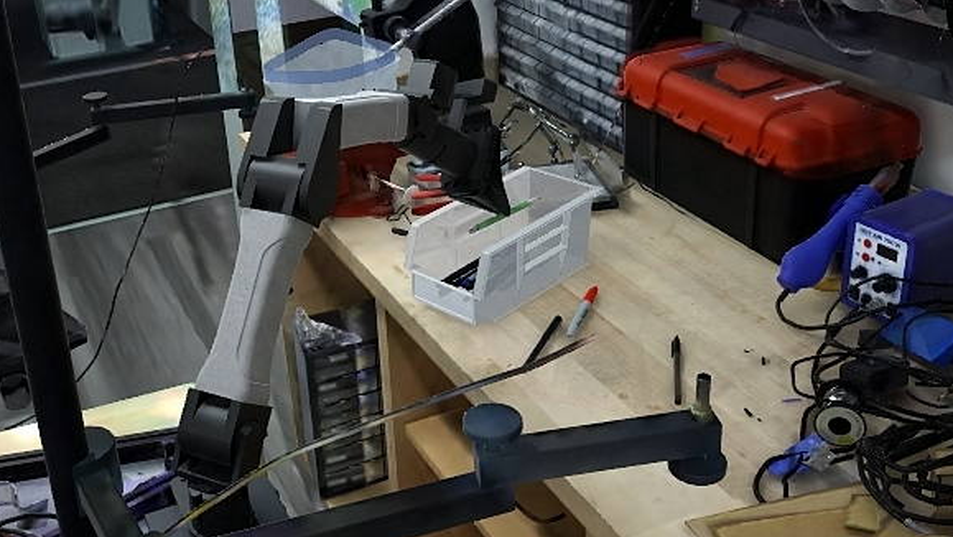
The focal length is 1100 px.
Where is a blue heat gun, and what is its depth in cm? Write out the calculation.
Location: (822, 247)
Opposite edges: (782, 288), (900, 170)
Apparent span = √((900 - 782)² + (288 - 170)²) = 167 px
True span ≈ 23.5 cm
Distance = focal length · true span / apparent span = 1100 · 23.5 / 167 = 154.8 cm
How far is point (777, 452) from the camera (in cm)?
122.4
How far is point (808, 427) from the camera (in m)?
1.261
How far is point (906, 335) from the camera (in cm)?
136.8
